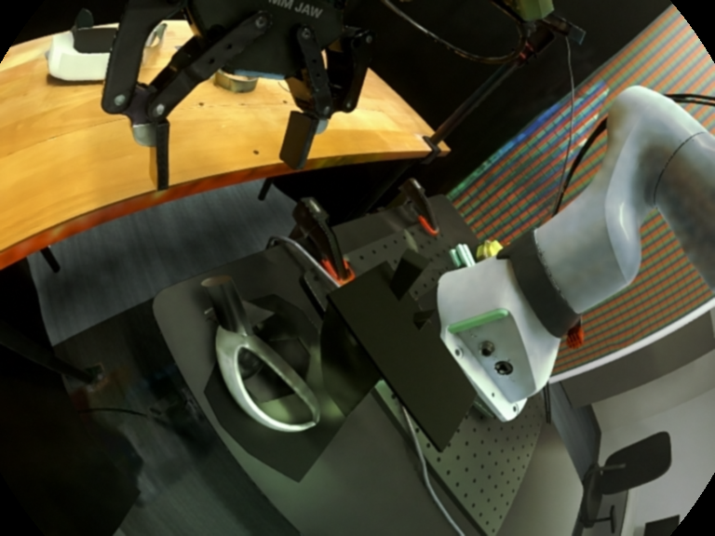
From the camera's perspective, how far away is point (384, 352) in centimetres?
14.5

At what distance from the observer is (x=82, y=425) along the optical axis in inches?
19.87

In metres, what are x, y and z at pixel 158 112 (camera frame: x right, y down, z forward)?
(-0.084, -0.066, 0.086)

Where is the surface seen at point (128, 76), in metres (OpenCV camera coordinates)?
(-0.086, -0.072, 0.065)

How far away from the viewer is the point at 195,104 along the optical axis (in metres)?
0.32

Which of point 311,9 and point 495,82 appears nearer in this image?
point 311,9

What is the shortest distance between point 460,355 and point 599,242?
0.20m

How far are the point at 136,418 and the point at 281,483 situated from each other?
0.89 metres

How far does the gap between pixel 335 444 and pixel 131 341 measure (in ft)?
3.16

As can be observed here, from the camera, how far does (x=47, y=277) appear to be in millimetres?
628

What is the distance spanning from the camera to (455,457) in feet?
0.92

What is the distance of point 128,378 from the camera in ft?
2.33

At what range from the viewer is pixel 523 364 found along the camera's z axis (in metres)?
0.27

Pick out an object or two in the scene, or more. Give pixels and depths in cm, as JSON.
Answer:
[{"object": "looped handle", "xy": [235, 358], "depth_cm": 19.1}]

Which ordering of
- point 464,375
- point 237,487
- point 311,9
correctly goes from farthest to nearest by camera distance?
point 237,487 > point 464,375 > point 311,9

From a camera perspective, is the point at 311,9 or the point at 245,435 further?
the point at 245,435

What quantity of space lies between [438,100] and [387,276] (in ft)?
3.03

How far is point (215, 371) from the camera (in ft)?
0.68
